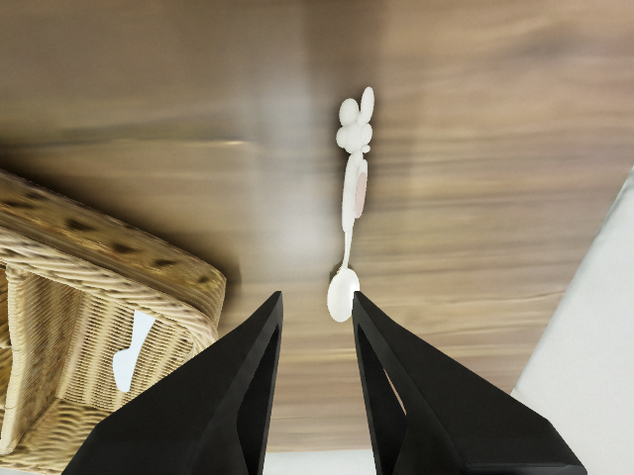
Question: How far from the camera would you say point (x=110, y=124) is? Use a full sentence.
Answer: From where the picture was taken, point (x=110, y=124) is about 0.161 m away.

Question: What's the remaining forward stroke to the light blue knife located at (x=120, y=359)? Use a full sentence.
Answer: Looking down the gripper's axis, the fingertips are behind the light blue knife located at (x=120, y=359) by 0.082 m.

Question: pointing at the rabbit-handled spoon located at (x=341, y=305): required horizontal and vertical move
Use a full sentence.
Answer: Centering the claw on the rabbit-handled spoon located at (x=341, y=305) means moving it 0.024 m to the right and 0.079 m down.

Question: Using the camera on the wrist, should the hand be nudged up or down to point right at the light blue knife located at (x=120, y=359)? Use a full sentence.
Answer: In the camera picture, the jaws need to travel toward the light blue knife located at (x=120, y=359) by going down.

Question: Which way, up or down in the wrist camera picture, should the jaws move so they point straight at point (x=508, y=73)? Use a full sentence.
Answer: In my own camera frame, to point at point (x=508, y=73) I have to go up.

Question: What forward advance puts the fingertips level with the rabbit-handled spoon located at (x=341, y=305)? Use a full sentence.
Answer: Along where the gripper points, the separation between its tips and the rabbit-handled spoon located at (x=341, y=305) is 0.083 m.

Question: what depth is point (x=508, y=73) at
Use a full sentence.
Answer: The z-distance from the camera to point (x=508, y=73) is 0.150 m.

